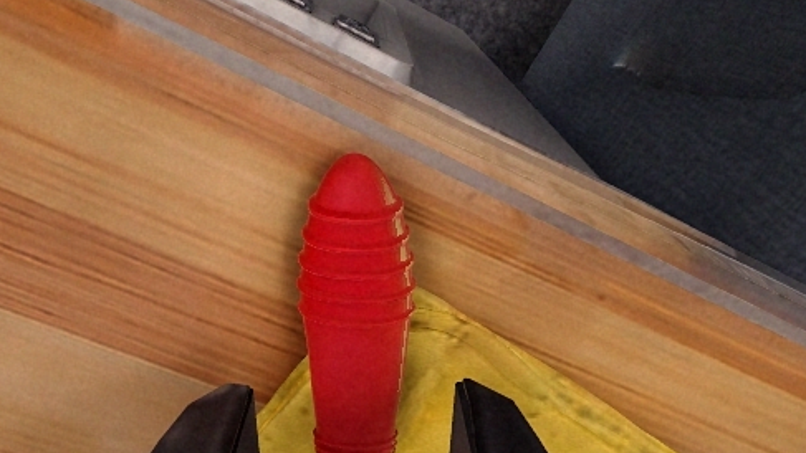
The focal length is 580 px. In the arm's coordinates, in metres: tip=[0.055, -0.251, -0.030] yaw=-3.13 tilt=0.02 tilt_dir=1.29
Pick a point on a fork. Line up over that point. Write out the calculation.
Fork: at (353, 422)
Going straight down, the gripper lands at: (354, 398)
Offset right in the picture ≈ 0.000 m
Offset up in the picture ≈ -0.008 m
Picture right, in the arm's axes = (cos(yaw), sin(yaw)) = (cos(-3.13), sin(-3.13)) = (-1.000, -0.012)
Picture up, in the arm's axes = (-sin(yaw), cos(yaw)) = (0.012, -1.000)
Move = offset right × picture right + offset up × picture up = 0.000 × (-1.000, -0.012) + (-0.008) × (0.012, -1.000) = (0.000, 0.008) m
Target = tip + move = (0.055, -0.251) + (0.000, 0.008) = (0.055, -0.243) m
Distance to move = √(0.000² + 0.008²) = 0.008 m
Lined up to begin with (within 0.02 m)? 0.008 < 0.02, so yes
